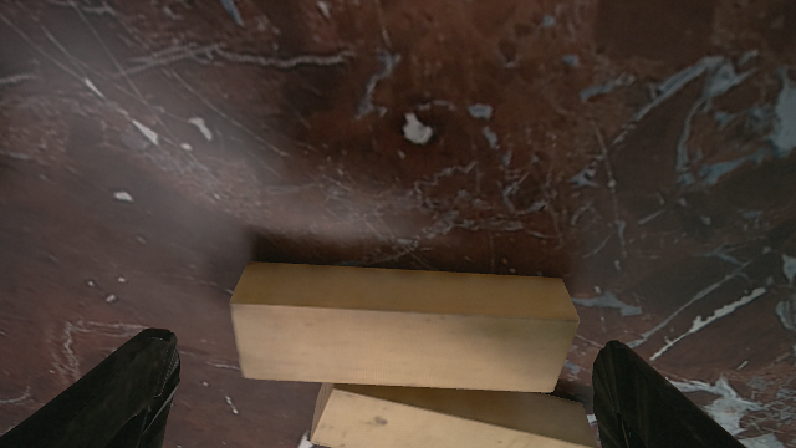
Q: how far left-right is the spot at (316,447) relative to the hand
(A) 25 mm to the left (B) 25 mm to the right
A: A
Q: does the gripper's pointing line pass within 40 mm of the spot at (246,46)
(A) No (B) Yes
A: A
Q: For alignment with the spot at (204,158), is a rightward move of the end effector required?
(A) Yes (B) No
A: B
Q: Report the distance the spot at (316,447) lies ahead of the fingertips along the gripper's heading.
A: 10 mm
